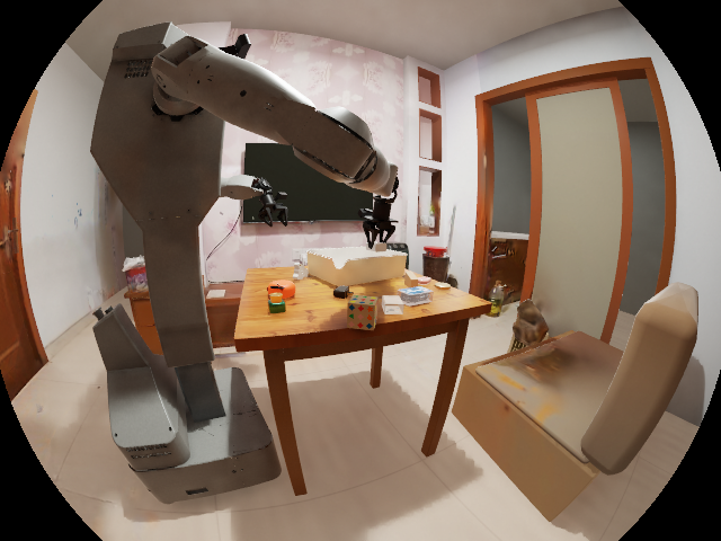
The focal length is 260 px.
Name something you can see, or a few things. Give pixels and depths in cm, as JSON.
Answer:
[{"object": "patterned cube", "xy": [362, 309], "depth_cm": 50.4}, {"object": "blue dental floss box", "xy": [411, 292], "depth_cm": 67.1}, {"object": "white storage tray", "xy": [361, 265], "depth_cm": 83.5}]

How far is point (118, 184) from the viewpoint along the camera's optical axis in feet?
1.32

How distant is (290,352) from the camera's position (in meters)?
0.53

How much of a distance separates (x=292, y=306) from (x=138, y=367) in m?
0.54

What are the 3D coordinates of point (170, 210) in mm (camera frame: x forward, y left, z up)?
(504, 469, 149)

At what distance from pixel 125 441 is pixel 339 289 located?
30.49 inches

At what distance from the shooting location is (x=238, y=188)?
1.03 metres

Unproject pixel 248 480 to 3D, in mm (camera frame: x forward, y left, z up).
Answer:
(580, 362, -679)

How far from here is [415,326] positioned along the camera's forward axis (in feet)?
1.92

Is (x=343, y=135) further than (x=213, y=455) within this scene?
No

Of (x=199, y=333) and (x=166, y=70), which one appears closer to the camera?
(x=166, y=70)

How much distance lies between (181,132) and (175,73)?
21.7 cm

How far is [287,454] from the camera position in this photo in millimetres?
578

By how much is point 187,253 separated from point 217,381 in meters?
0.62

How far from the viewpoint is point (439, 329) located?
685mm

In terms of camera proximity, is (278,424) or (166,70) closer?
(166,70)

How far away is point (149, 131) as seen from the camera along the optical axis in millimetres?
418

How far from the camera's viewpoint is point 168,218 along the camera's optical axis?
0.50 metres
